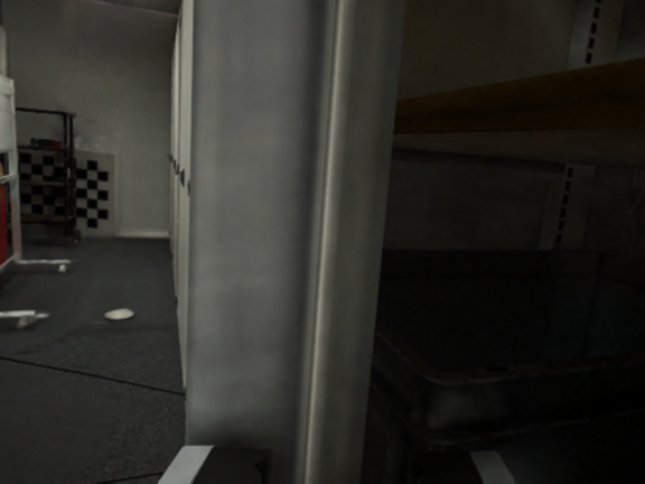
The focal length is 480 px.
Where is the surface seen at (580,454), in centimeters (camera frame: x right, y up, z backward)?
(20.8, -17.1, -37.2)

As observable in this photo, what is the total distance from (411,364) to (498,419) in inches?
3.06

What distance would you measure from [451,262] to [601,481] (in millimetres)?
388

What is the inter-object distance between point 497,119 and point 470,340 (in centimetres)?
60.6

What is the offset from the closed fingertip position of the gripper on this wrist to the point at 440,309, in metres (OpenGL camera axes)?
(0.183, -0.064, -0.655)

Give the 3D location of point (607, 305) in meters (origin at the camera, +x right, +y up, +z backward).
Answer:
(0.504, -0.112, -0.813)

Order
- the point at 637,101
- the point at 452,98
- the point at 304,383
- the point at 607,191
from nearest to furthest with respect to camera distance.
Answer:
the point at 304,383 → the point at 637,101 → the point at 452,98 → the point at 607,191

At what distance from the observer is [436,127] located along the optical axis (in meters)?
0.283

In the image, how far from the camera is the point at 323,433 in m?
0.066

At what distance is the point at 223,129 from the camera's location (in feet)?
0.245

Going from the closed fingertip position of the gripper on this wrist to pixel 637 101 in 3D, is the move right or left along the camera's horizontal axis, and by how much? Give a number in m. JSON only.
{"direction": "right", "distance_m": 0.106}

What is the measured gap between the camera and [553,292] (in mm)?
807

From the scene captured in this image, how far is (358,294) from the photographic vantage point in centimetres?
6.2

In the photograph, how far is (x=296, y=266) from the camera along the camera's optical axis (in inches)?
3.17

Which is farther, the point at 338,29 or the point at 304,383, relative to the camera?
the point at 304,383

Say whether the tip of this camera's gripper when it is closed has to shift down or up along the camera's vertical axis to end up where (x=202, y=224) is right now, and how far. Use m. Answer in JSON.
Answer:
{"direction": "up", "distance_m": 0.045}

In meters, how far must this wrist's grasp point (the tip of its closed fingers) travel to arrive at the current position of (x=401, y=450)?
0.303

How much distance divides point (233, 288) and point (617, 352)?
0.903 meters

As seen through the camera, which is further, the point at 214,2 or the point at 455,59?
the point at 455,59

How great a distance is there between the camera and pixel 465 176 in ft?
2.704

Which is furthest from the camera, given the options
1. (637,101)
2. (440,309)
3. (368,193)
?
(440,309)

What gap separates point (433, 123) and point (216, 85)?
0.765 feet

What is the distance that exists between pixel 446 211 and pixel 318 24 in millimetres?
785

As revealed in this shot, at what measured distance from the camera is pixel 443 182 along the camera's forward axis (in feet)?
2.668

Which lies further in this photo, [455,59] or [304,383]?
[455,59]

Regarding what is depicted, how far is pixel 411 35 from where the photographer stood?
74.2 cm

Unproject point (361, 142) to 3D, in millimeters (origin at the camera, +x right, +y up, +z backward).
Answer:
(5, 12, -58)
